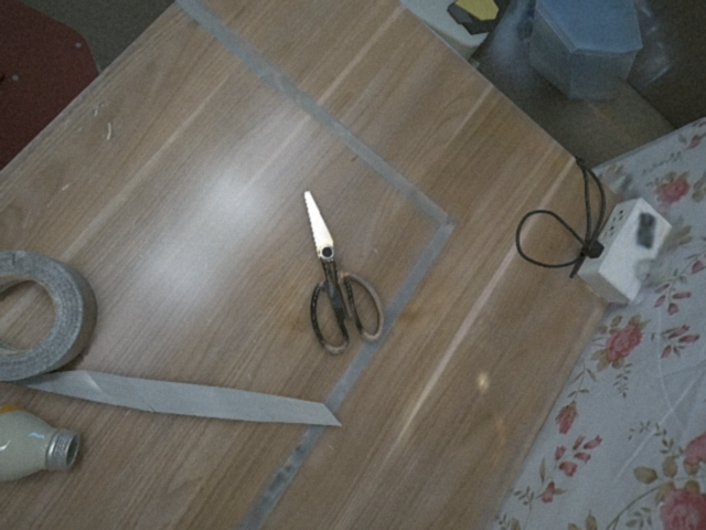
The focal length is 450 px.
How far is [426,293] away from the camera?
0.612m

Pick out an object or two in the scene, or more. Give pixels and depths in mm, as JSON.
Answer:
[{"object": "grey duct tape roll", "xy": [24, 372], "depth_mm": 448}, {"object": "white power socket box", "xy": [630, 258], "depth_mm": 642}]

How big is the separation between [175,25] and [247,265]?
0.317m

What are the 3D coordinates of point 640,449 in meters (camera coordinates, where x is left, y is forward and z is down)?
(-0.310, 0.487, 0.199)

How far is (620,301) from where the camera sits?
68.0cm

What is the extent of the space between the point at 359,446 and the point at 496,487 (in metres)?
0.201

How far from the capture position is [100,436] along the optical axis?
0.500 meters

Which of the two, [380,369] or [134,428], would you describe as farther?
[380,369]

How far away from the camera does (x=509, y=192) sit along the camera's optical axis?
66.1 cm

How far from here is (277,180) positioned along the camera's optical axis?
58.0 centimetres

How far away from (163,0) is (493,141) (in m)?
1.303

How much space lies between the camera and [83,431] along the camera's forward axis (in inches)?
19.56

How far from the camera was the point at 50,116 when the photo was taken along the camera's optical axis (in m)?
1.029

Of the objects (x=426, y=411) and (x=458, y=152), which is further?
(x=458, y=152)

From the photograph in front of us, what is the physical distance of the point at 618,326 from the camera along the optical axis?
2.117 feet

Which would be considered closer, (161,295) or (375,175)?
(161,295)

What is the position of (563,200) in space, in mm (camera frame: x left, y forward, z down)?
(-317, 682, -97)

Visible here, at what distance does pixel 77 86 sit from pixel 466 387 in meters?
1.076
